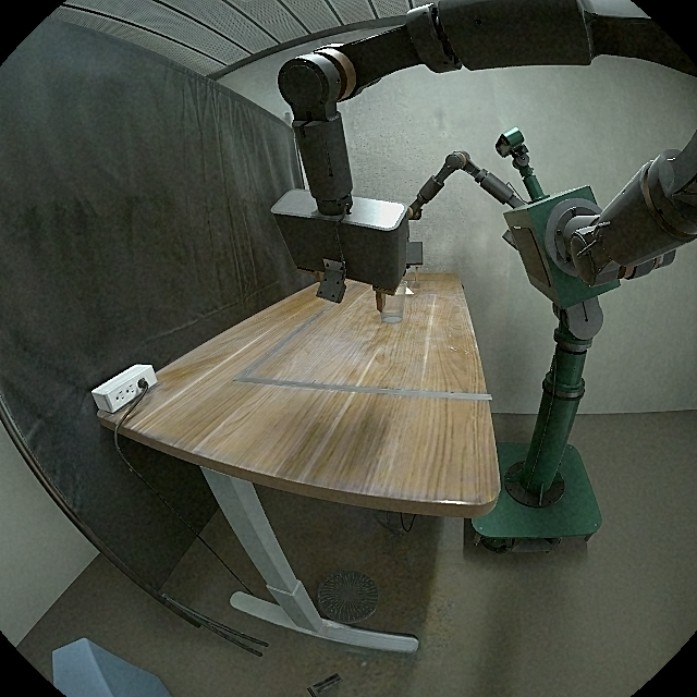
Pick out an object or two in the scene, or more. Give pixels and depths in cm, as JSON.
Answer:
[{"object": "dark grey disc", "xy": [349, 588], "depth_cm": 81.2}, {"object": "white box", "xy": [137, 377], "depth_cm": 54.4}]

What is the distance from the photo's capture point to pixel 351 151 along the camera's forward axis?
146.9cm

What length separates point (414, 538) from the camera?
3.494 feet

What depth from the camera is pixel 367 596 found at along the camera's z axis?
2.637ft

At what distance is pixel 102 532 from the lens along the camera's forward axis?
436 millimetres

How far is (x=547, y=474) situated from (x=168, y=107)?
160.2cm

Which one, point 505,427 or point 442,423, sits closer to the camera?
point 442,423

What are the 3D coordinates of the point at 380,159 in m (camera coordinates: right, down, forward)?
(0.173, -1.016, 1.443)

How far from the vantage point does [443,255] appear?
1543 millimetres

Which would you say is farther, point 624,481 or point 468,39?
point 624,481

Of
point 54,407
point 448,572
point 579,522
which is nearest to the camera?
point 54,407

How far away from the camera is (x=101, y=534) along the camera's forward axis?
1.414 ft

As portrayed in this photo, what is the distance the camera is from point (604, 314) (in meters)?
1.338

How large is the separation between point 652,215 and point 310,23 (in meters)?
1.943

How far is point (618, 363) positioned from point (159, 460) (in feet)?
7.472

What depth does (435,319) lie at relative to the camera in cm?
83.0

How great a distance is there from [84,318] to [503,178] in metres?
1.768

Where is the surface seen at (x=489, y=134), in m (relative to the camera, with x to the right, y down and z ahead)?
(0.731, -1.109, 1.216)
